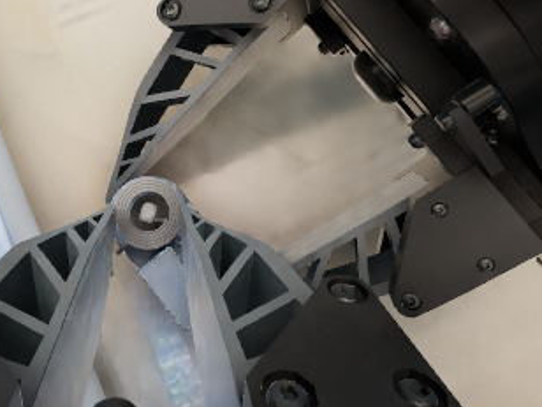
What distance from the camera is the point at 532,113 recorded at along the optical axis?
0.299ft

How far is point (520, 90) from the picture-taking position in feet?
0.283

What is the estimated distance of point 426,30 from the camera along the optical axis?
9.3 cm

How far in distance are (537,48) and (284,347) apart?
70 millimetres

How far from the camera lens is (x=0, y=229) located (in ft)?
0.314

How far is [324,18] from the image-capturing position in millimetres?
123

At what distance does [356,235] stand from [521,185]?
0.036 metres

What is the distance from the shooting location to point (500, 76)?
0.084 m

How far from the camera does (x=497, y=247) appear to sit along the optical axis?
103 millimetres

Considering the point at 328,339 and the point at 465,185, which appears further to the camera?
the point at 465,185

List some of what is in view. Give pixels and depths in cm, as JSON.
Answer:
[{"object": "grey spiral spring", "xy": [136, 219], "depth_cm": 12.0}]

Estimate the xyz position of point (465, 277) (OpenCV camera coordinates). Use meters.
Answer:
(0.041, 0.016, 0.105)

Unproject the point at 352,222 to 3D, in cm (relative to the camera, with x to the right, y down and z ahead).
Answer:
(1.9, 0.5, 11.8)

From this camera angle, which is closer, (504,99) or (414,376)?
(414,376)

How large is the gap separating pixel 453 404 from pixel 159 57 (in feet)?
0.325

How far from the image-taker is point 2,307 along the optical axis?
0.058 m

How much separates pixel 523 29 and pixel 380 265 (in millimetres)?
67

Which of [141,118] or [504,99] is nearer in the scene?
[504,99]
